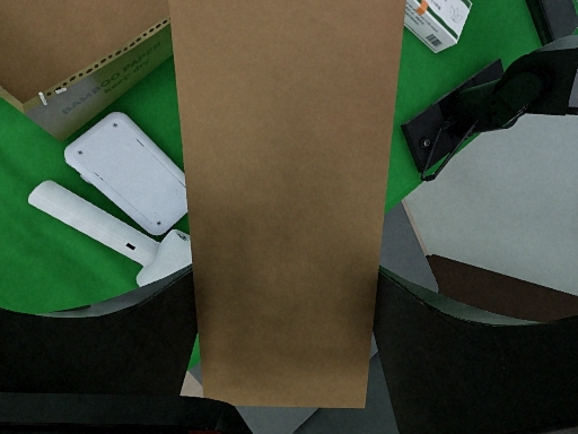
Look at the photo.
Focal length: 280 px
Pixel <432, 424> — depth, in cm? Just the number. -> 8.2
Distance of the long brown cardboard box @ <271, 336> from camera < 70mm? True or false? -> False
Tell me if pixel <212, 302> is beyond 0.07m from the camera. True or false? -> True
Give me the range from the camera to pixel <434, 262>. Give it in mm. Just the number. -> 1319
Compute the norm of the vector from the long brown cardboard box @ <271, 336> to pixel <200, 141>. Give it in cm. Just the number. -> 9.0
